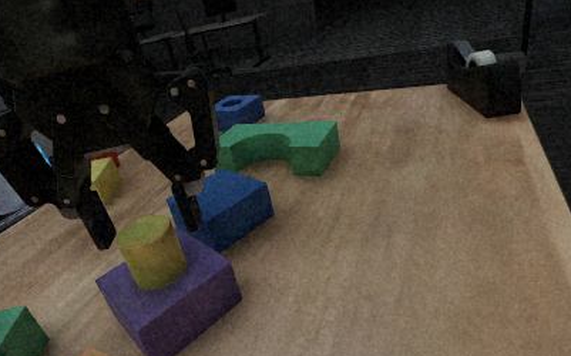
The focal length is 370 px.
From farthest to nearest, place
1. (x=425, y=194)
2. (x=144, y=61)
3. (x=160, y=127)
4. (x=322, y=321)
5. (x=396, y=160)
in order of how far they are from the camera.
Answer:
(x=396, y=160) → (x=425, y=194) → (x=322, y=321) → (x=160, y=127) → (x=144, y=61)

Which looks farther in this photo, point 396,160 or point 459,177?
point 396,160

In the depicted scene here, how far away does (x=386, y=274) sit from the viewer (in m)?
0.279

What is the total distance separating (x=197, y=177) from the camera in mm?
230

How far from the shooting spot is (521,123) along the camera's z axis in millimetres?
453

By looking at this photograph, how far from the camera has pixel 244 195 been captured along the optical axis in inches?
13.46

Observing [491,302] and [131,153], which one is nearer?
[491,302]

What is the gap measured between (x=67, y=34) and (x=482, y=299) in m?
0.279

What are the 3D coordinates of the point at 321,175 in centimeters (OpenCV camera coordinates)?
(3.9, -0.2, 42.6)

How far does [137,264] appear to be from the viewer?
237 mm

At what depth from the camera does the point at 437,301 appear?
9.86 inches

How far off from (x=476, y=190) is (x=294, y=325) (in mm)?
214

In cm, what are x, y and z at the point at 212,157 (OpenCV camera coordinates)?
(-4.4, -1.2, 21.9)

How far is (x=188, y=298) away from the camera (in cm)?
24.0

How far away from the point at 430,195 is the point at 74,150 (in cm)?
29.9

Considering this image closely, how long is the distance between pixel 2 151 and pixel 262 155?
0.317 m

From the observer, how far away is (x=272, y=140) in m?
0.476
